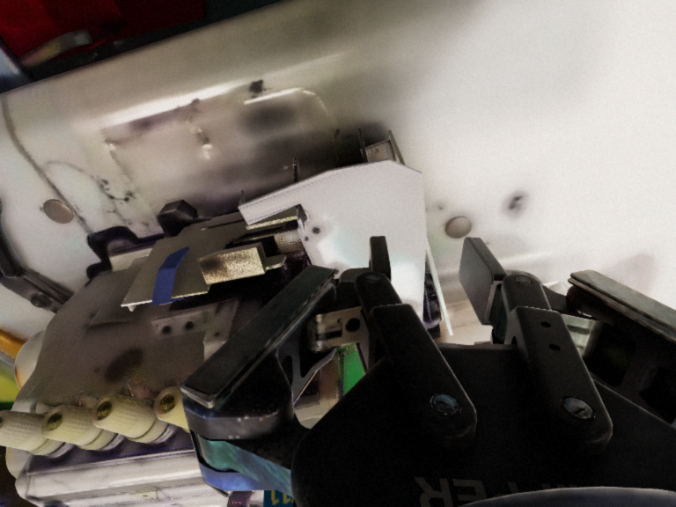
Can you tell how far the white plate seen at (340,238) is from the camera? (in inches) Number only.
10.5

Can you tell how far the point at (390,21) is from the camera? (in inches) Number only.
11.4

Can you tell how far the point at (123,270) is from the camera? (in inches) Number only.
16.1

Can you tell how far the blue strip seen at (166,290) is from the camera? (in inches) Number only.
11.3

